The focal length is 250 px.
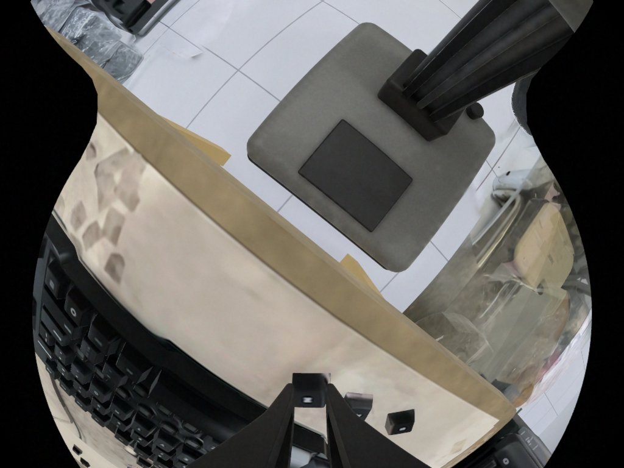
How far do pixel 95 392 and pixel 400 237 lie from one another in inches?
21.74

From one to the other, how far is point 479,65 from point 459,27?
0.173 feet

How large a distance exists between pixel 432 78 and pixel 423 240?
1.123ft

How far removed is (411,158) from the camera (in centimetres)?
50.0

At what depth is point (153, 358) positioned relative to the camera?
0.106 meters

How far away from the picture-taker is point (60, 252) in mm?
95

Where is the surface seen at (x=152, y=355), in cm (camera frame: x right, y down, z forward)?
(-8.7, 6.6, 10.7)

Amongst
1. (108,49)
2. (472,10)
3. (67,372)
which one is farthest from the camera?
(108,49)

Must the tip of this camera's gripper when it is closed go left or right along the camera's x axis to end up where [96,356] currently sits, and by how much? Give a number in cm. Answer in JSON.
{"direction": "left", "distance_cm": 12.5}

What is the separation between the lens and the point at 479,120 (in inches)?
19.09

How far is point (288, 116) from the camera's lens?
484 mm

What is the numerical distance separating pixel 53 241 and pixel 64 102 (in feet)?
0.539

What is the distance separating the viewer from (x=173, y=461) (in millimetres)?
114

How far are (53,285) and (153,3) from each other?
3.082ft

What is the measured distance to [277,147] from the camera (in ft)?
1.620

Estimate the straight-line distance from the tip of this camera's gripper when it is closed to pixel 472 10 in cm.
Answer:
36.7

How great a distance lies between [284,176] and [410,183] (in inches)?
10.48

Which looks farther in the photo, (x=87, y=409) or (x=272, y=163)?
(x=272, y=163)

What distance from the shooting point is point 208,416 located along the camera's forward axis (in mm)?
101

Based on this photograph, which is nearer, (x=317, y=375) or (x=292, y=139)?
(x=317, y=375)

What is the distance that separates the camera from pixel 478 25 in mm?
157

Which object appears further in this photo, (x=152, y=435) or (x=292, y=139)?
(x=292, y=139)

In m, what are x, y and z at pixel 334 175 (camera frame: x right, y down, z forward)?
(0.045, -0.119, 0.497)

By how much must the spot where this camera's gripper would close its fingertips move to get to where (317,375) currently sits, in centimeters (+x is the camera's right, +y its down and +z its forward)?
(0.4, -1.0, 0.1)

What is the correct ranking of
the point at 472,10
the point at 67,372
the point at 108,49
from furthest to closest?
the point at 108,49, the point at 472,10, the point at 67,372

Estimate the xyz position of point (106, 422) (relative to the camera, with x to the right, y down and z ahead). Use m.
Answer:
(-0.161, 0.148, 0.109)

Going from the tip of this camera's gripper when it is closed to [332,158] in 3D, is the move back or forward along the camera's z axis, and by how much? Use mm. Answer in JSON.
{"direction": "forward", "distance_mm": 384}
